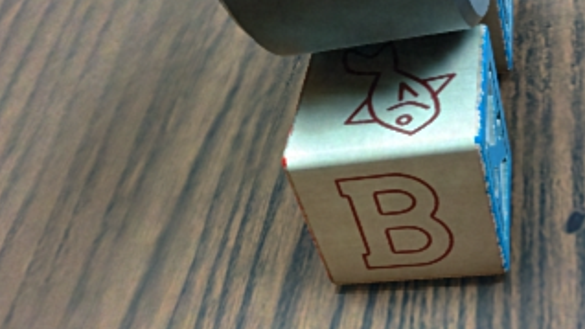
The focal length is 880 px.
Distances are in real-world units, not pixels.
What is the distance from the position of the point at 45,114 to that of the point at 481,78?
132 millimetres

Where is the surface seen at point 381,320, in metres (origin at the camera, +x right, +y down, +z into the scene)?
(0.015, 0.026, 0.143)

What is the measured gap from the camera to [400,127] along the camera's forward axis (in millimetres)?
129

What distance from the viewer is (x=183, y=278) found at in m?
0.17

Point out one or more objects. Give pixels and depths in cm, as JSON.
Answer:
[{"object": "block", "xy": [372, 147], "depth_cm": 12.8}]

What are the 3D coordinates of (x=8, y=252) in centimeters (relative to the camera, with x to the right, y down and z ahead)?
(-6.1, 1.9, 18.8)

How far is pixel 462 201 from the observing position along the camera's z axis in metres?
0.13

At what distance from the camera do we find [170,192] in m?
0.19

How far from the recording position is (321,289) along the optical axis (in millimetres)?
152

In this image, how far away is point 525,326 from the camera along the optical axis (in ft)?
0.44

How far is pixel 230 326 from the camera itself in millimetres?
152

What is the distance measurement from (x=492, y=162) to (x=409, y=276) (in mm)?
25

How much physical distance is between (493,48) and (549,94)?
1.4 cm

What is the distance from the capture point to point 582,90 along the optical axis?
171mm
